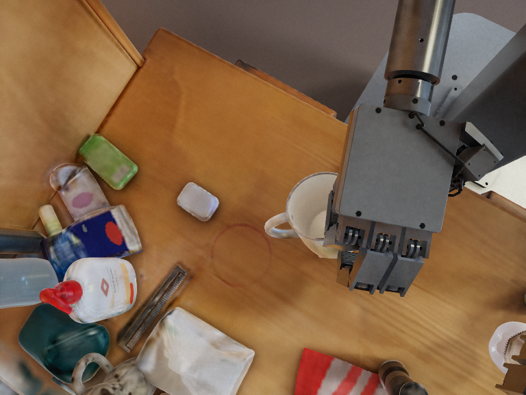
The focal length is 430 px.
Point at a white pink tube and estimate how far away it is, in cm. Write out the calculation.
Pixel: (74, 177)
Opposite edges: (63, 200), (95, 179)
Size in pixels = sqrt((95 - 63)^2 + (200 - 179)^2) = 38 px
Actual size ≈ 5.6 cm
Depth = focal length * actual size / size in pixels = 430 * 5.6 / 38 = 63.4 cm
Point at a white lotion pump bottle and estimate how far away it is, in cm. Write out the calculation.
Pixel: (96, 280)
Opposite edges: (96, 257), (106, 318)
Size in pixels = sqrt((106 - 96)^2 + (318 - 257)^2) = 62 px
Actual size ≈ 8.0 cm
Depth = focal length * actual size / size in pixels = 430 * 8.0 / 62 = 55.5 cm
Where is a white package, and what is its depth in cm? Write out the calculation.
Pixel: (176, 368)
Opposite edges: (149, 336), (238, 388)
Size in pixels = sqrt((238 - 149)^2 + (388 - 336)^2) = 103 px
Actual size ≈ 14.0 cm
Depth = focal length * actual size / size in pixels = 430 * 14.0 / 103 = 58.4 cm
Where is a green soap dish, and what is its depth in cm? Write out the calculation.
Pixel: (101, 147)
Opposite edges: (97, 173), (118, 149)
Size in pixels = sqrt((118 - 97)^2 + (173 - 149)^2) = 32 px
Actual size ≈ 4.8 cm
Depth = focal length * actual size / size in pixels = 430 * 4.8 / 32 = 64.5 cm
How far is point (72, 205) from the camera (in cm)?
63.8
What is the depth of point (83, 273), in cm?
50.0
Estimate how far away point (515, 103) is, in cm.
63.1
